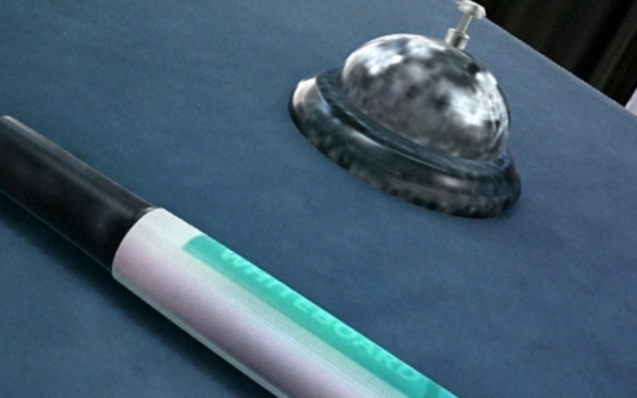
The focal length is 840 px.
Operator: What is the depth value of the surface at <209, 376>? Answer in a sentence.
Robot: Along the camera's viewing axis, the surface at <209, 376> is 15.2 cm out.
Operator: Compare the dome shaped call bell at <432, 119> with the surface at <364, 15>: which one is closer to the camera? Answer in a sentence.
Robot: The dome shaped call bell at <432, 119> and the surface at <364, 15> differ in depth, and the closer of them is the dome shaped call bell at <432, 119>.
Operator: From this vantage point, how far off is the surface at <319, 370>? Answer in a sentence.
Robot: The z-distance from the camera to the surface at <319, 370> is 14.4 cm.
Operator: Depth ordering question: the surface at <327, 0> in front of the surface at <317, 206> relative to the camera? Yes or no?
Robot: no
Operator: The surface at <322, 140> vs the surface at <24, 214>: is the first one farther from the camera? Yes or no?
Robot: yes
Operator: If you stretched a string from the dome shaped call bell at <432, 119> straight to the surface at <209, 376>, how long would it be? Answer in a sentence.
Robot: The distance from the dome shaped call bell at <432, 119> to the surface at <209, 376> is 12.8 cm.
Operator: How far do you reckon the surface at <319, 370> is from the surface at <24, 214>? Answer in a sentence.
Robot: The estimated distance from the surface at <24, 214> to the surface at <319, 370> is 7.2 cm.
